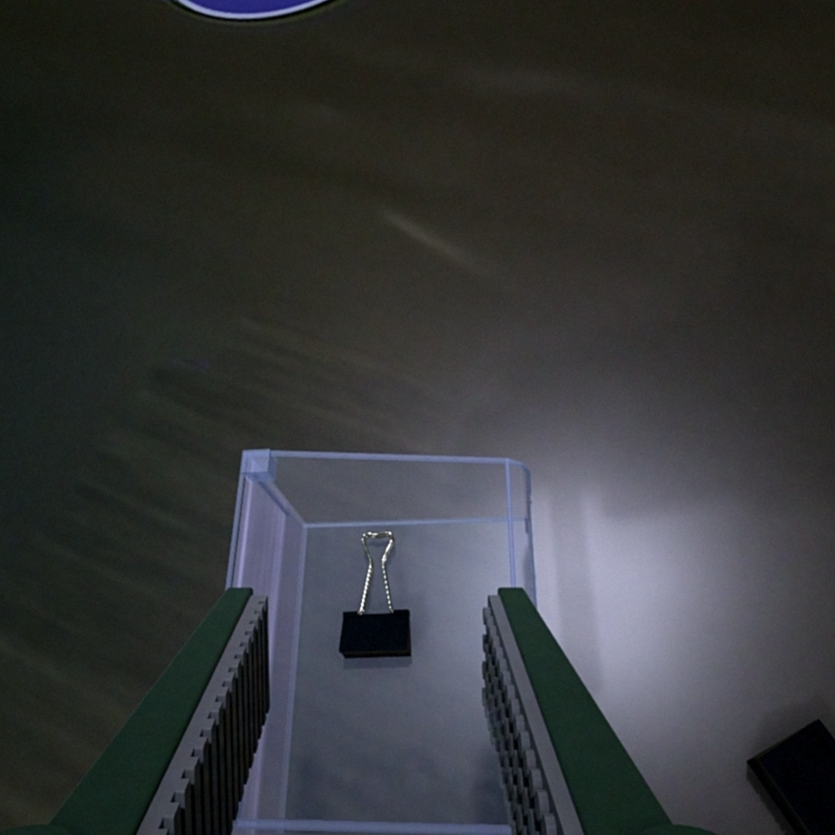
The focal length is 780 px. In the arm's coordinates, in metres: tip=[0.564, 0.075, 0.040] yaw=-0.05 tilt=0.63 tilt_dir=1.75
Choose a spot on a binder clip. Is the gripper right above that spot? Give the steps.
Binder clip: pixel (371, 637)
Going straight down, the gripper lands at: (428, 703)
Gap right in the picture ≈ -0.014 m
Gap up in the picture ≈ 0.016 m
Picture right, in the arm's axes = (cos(yaw), sin(yaw)) = (cos(-0.05), sin(-0.05)) = (0.999, -0.050)
Picture up, in the arm's axes = (-sin(yaw), cos(yaw)) = (0.050, 0.999)
Move = gap right × picture right + gap up × picture up = -0.014 × (0.999, -0.050) + 0.016 × (0.050, 0.999) = (-0.013, 0.017) m
New position = tip + move = (0.564, 0.075) + (-0.013, 0.017) = (0.551, 0.092) m
Length of the move = √((-0.013)² + 0.017²) = 0.021 m
Lined up (within 0.02 m)? 0.021 ≥ 0.02, so no
